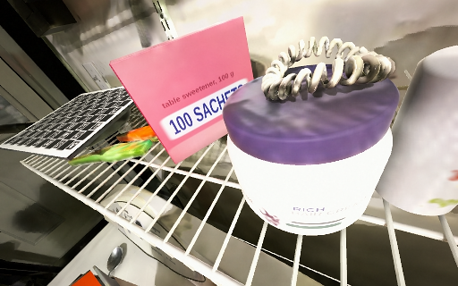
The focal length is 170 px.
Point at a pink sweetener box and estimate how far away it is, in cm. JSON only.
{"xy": [184, 124], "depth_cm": 20.1}
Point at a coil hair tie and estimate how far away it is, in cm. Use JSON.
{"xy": [377, 67], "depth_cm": 6.5}
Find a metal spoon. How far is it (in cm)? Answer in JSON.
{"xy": [114, 259], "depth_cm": 45.4}
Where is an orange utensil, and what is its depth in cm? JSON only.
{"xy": [133, 136], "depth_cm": 29.4}
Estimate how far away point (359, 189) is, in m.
0.09
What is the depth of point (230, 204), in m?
0.88
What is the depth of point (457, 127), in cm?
7.2
